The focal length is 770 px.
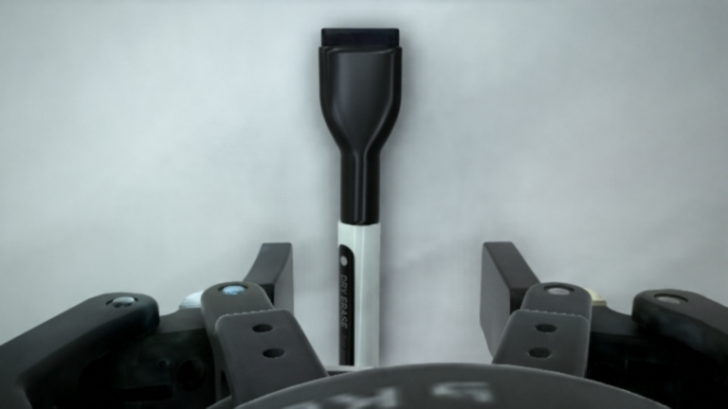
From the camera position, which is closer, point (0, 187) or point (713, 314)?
point (713, 314)

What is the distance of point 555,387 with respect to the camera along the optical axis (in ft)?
0.172

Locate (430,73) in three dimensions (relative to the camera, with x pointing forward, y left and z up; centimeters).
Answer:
(19.1, -1.7, 3.3)

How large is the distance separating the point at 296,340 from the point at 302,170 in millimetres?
92

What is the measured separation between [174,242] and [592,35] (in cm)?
11.8

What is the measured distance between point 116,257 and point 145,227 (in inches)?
0.45

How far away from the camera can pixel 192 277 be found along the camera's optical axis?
0.202m

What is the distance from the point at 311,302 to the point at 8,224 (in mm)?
81

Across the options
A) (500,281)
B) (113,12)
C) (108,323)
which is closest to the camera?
(108,323)

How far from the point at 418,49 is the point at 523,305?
0.079 m

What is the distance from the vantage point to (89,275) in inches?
7.93

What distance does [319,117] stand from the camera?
193mm

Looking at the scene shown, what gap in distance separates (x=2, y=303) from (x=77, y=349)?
9.9 cm

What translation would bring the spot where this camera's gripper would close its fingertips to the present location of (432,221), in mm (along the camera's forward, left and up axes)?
(9, -12, 15)

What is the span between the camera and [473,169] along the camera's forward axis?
0.646 ft

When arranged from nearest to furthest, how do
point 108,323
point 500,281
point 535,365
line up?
point 535,365 → point 108,323 → point 500,281

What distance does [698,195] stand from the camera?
0.199 meters

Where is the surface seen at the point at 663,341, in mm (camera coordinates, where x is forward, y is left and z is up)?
(133, -52, -24)

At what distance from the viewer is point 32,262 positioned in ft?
0.658

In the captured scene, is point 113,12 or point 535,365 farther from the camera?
point 113,12

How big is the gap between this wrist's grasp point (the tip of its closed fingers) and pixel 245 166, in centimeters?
4.6

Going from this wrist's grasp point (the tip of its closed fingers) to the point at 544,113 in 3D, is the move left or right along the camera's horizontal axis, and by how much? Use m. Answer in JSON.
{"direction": "right", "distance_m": 0.040}

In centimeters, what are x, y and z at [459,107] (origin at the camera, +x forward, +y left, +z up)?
(19.3, -2.4, 2.4)

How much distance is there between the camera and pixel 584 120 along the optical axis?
19.4 centimetres

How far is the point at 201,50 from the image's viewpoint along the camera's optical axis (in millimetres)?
189

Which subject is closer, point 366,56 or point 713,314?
point 713,314
